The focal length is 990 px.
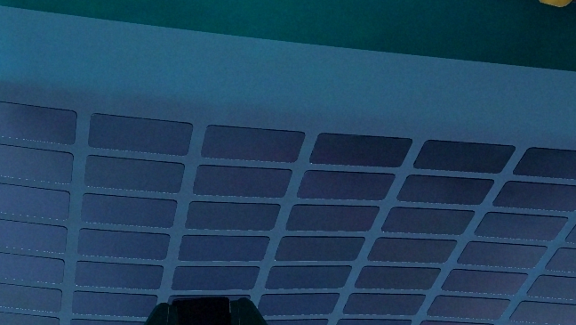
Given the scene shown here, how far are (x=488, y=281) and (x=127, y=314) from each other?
0.080 metres

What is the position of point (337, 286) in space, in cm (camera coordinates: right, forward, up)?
(1.1, 21.8, -2.7)

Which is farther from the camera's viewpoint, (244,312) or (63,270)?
(63,270)

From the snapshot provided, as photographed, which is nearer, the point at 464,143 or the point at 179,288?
the point at 464,143

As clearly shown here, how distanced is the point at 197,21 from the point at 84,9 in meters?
0.018

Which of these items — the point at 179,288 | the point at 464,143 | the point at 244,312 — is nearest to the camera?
the point at 244,312

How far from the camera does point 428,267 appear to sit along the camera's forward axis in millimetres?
217

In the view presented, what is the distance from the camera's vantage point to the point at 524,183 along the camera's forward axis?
195 millimetres

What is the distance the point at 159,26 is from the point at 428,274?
9.0cm

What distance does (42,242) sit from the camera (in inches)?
7.64

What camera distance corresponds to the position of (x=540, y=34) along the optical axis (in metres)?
0.169

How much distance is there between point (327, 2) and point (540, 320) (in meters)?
0.112

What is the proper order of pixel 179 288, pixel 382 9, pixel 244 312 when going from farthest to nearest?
pixel 179 288, pixel 382 9, pixel 244 312

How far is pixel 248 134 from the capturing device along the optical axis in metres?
0.175

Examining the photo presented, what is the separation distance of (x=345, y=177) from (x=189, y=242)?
0.035m

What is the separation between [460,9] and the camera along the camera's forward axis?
164 millimetres

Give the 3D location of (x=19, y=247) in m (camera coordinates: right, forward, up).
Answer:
(-0.054, 0.195, -0.017)

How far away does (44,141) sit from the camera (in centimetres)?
17.3

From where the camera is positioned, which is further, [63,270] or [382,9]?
[63,270]

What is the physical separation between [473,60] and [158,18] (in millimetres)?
55

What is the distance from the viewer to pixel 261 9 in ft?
0.528

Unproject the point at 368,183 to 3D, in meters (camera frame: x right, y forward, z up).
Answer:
(0.015, 0.190, -0.004)

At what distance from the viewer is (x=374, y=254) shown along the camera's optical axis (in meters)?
0.210
